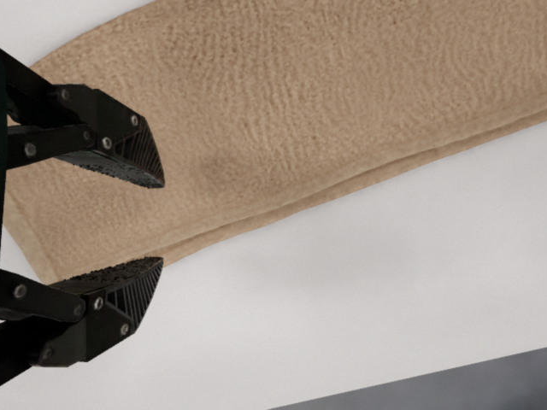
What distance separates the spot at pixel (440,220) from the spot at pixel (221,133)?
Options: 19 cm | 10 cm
19 cm
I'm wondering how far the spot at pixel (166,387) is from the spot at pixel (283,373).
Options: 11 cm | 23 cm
11 cm
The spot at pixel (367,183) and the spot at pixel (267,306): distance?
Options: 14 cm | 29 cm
14 cm
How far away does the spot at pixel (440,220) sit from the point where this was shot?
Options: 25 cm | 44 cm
25 cm
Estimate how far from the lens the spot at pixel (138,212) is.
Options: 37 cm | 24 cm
24 cm
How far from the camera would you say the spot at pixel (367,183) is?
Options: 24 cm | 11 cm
24 cm
